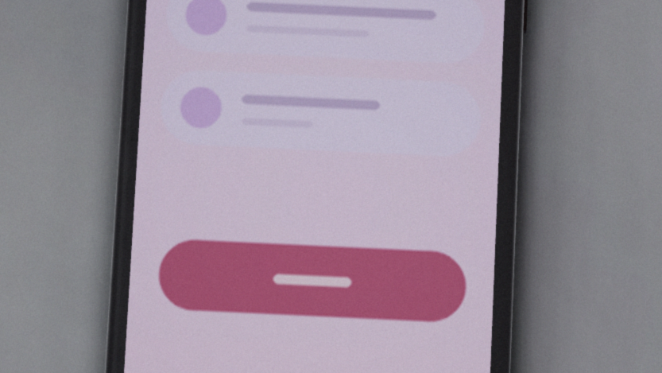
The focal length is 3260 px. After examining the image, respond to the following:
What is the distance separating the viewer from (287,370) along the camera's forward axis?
0.592 metres

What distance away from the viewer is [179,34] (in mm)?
605

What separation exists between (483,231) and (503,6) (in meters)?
0.043

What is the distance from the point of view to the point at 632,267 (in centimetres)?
60.7

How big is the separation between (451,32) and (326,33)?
0.91 inches

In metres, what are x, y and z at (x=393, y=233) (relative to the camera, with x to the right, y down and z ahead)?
(0.012, 0.009, 0.597)

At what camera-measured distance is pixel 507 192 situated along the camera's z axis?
1.966ft

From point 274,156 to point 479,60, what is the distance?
0.042m

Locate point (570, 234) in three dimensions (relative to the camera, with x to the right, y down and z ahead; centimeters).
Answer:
(4.5, 0.9, 60.9)

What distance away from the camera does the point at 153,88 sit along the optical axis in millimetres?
603

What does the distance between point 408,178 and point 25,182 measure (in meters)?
0.073

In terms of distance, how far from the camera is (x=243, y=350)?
59.3 cm

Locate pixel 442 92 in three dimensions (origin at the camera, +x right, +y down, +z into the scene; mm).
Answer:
(21, -17, 602)

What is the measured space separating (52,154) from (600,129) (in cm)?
10.3

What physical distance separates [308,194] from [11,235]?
5.7 cm

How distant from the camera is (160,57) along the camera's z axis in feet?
1.981

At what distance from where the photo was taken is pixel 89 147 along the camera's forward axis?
612 mm

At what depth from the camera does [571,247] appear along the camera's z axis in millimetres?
608
